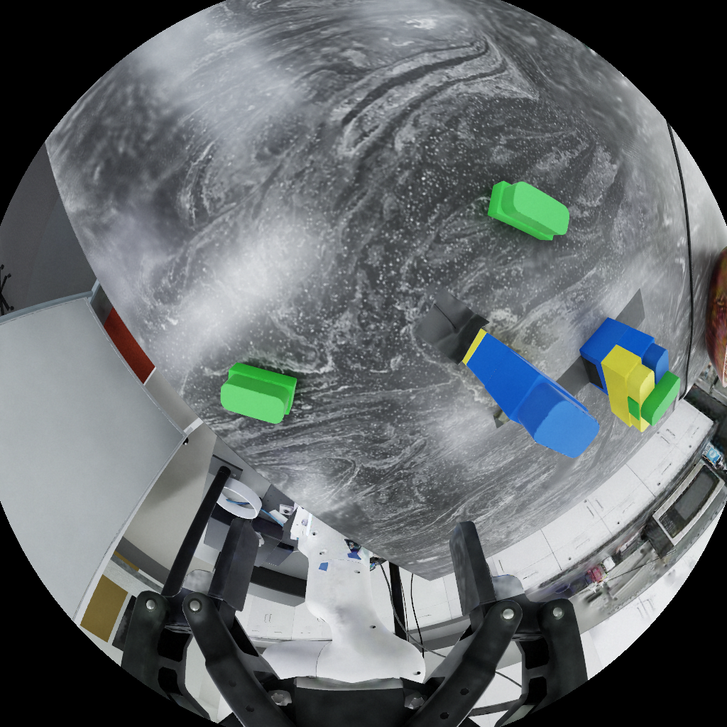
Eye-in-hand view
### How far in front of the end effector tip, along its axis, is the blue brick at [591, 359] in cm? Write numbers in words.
fourteen centimetres

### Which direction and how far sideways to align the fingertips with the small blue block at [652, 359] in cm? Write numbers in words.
right twenty-nine centimetres

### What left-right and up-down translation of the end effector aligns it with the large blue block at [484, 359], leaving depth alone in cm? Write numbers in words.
right nine centimetres; up three centimetres

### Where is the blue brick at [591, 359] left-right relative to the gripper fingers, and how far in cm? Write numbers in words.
right twenty-six centimetres

